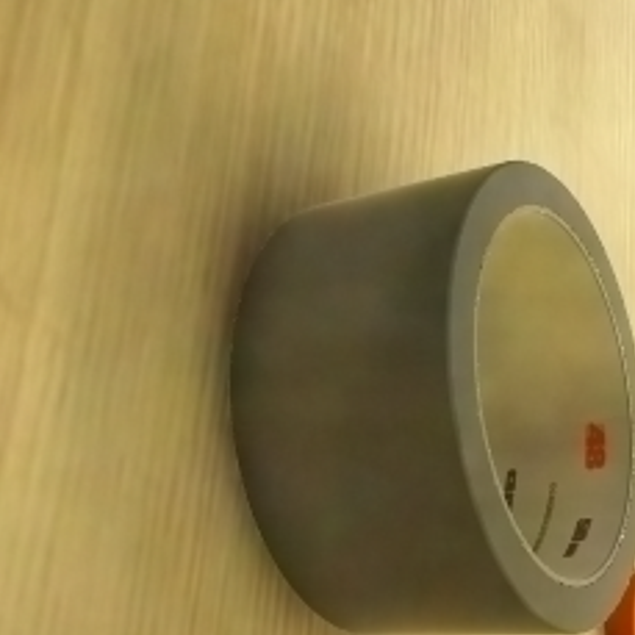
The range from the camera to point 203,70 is nine inches.
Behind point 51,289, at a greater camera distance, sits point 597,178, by nine inches.
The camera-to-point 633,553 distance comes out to ten inches.
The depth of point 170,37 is nine inches.
